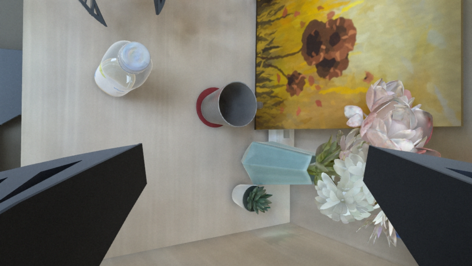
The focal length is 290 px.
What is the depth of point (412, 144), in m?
0.33
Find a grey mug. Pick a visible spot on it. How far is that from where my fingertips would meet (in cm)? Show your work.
Where the fingertips would meet: pixel (253, 185), depth ≈ 7.7 cm
Grey mug: pixel (225, 105), depth ≈ 65.4 cm
Ahead = object depth - fingertip depth = 65.4 - 7.7 = 57.7 cm
Right of the fingertips ≈ -2.8 cm
Down from the fingertips ≈ -7.5 cm
Distance = √(ahead² + right² + down²) = √(57.7² + (-2.8)² + (-7.5)²) = 58.3 cm
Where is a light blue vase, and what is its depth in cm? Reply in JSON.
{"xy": [284, 164], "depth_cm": 55.4}
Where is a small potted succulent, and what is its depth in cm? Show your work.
Location: (247, 193)
Edge pixels: (248, 211), (256, 185)
Apparent size = √((256 - 248)² + (211 - 185)²) = 27 px
Actual size ≈ 5.8 cm
Distance = focal length × actual size / apparent size = 290 × 5.8 / 27 = 62.3 cm
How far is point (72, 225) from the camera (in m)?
0.05
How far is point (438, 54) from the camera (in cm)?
42.8
